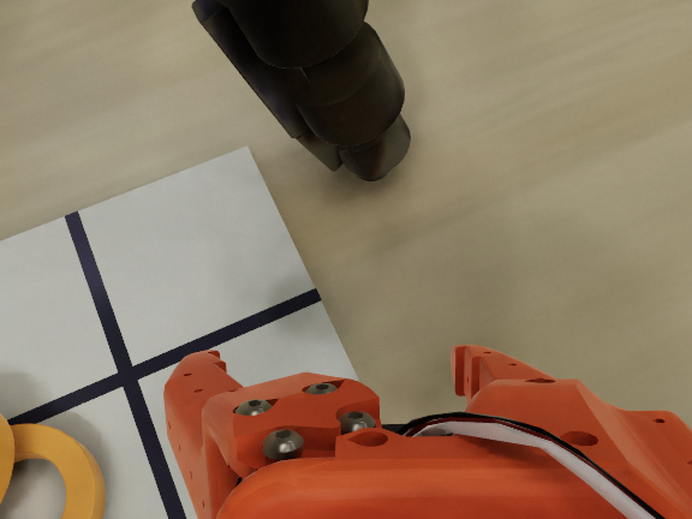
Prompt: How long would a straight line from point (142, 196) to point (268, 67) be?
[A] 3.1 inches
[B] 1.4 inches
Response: A

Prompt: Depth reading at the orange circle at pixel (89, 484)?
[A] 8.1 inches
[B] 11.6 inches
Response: A

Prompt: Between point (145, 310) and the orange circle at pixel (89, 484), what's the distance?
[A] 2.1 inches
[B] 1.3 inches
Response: A

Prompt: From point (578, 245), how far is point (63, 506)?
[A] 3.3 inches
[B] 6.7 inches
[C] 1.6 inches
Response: B

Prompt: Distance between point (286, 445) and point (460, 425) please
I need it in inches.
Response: 0.8 inches

